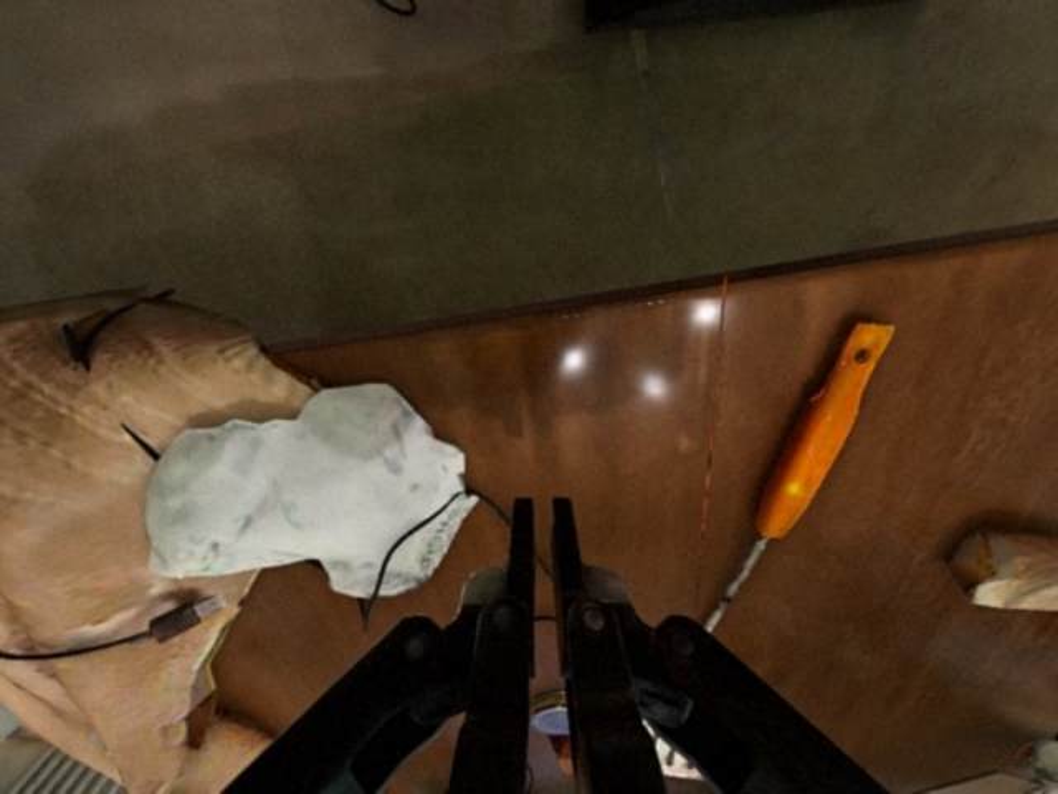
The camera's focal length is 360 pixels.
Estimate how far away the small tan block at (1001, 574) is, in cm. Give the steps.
Real span ≈ 3.7 cm
Edges: (998, 606), (1007, 531)
Span in pixels = √((1007 − 998)² + (606 − 531)²) = 76 px
Depth = focal length × real span ÷ span in pixels = 360 × 3.7 ÷ 76 = 17.5 cm
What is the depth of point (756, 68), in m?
0.688
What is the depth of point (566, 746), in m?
0.279
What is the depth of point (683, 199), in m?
0.792
